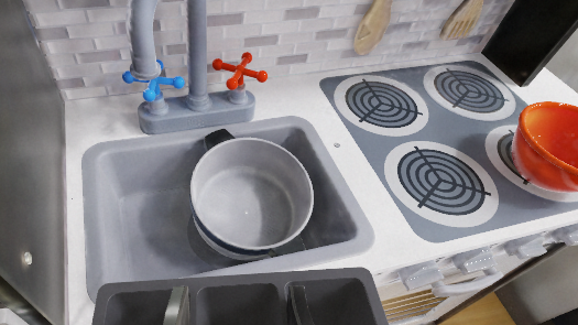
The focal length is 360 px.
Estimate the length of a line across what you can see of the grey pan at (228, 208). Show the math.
Actual size ≈ 12.4 cm
Opposite edges: (189, 187), (312, 208)
Size in pixels = √((312 - 189)² + (208 - 187)²) = 125 px
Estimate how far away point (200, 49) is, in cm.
33.5
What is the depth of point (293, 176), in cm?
39.6
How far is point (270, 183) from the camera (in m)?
0.428
